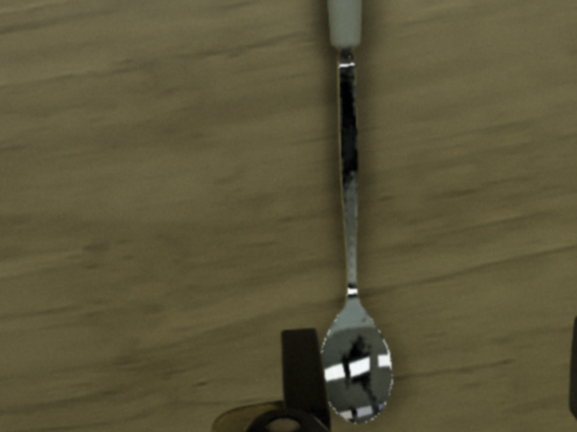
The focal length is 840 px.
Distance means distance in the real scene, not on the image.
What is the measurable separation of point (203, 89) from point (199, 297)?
65 millimetres

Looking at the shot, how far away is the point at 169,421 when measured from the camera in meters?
0.27

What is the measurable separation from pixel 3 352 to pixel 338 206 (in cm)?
11.5

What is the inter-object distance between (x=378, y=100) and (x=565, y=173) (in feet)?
0.21

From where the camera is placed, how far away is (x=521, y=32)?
0.25 metres

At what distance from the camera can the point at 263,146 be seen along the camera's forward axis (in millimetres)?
254

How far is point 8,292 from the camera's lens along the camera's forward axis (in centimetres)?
25.9

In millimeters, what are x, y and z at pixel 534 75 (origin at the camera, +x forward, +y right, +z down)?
(255, 74, -42)

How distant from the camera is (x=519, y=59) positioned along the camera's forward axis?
25.3cm

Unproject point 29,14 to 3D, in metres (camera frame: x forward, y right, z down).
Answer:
(0.242, -0.074, -0.057)

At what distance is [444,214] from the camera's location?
0.859ft

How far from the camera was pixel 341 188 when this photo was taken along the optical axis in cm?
25.4

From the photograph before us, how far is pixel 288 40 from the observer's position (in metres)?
0.25
